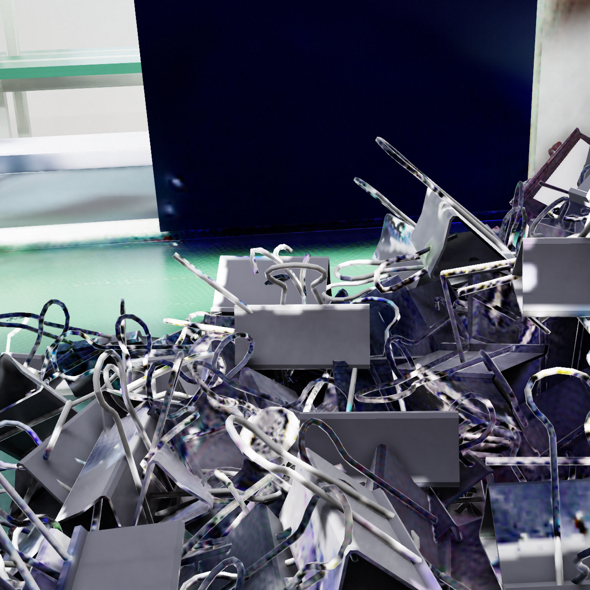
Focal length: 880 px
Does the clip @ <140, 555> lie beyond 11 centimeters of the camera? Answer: Yes.
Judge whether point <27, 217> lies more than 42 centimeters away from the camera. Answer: Yes.
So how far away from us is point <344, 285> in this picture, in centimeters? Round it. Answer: 40 centimeters.
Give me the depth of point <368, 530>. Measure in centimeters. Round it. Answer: 23 centimeters.
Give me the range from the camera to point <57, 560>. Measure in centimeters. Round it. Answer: 24 centimeters.
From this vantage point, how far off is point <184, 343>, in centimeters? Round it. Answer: 41 centimeters.
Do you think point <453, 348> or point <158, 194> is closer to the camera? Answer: Point <453, 348>.
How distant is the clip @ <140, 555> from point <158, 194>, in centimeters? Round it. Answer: 50 centimeters.
